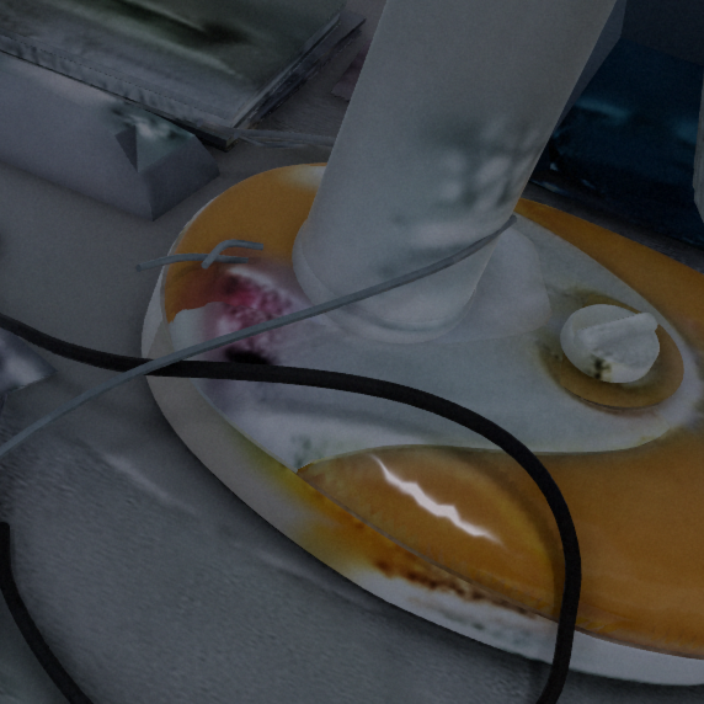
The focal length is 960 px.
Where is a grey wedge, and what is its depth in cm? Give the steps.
Pixel: (136, 152)
Edge pixels: (23, 169), (61, 75)
Size in the image = √((61 - 23)² + (169 - 75)²) = 101 px
Physical size ≈ 5.4 cm
Depth = focal length × physical size / size in the image = 960 × 5.4 / 101 = 51.3 cm
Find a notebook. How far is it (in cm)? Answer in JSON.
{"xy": [337, 44], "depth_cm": 61.2}
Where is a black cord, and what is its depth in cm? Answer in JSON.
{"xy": [448, 406], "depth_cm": 30.7}
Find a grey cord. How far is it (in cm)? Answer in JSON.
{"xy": [332, 304], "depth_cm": 32.3}
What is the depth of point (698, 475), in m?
0.353
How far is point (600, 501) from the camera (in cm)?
34.1
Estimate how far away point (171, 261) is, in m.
0.373
